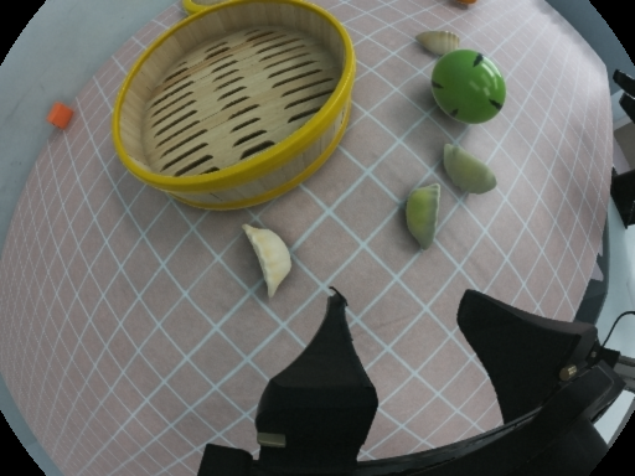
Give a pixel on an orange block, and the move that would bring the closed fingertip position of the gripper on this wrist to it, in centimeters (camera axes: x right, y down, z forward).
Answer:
(65,115), offset (-44.9, -23.1, 9.9)

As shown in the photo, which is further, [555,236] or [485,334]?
[555,236]

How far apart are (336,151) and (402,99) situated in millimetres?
93

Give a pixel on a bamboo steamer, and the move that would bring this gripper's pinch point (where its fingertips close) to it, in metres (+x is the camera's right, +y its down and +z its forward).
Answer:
[171, 51], offset (-0.202, -0.236, 0.068)

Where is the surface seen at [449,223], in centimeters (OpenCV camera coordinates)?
(11.8, -1.3, 20.0)

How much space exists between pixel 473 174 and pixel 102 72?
542 mm

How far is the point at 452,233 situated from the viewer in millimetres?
200

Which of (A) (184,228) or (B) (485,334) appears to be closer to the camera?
(B) (485,334)

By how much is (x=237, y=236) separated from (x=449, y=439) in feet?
1.00

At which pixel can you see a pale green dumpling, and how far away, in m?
(416, 222), 0.185 m

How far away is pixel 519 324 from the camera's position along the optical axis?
0.07 metres

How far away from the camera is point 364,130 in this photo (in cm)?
21.0

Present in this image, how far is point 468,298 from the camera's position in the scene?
10.9 centimetres

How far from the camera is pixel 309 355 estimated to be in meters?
0.06

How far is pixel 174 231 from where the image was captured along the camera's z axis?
0.20 m

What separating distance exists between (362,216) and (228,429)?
24.4cm

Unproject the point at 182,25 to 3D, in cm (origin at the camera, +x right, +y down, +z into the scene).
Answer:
(-13.9, -21.9, 16.2)

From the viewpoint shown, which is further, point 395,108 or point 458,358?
point 395,108

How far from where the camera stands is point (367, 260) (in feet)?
0.65

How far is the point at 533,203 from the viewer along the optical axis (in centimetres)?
20.1

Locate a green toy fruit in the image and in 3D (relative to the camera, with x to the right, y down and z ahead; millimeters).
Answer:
(484, 89), at (136, -121, 146)
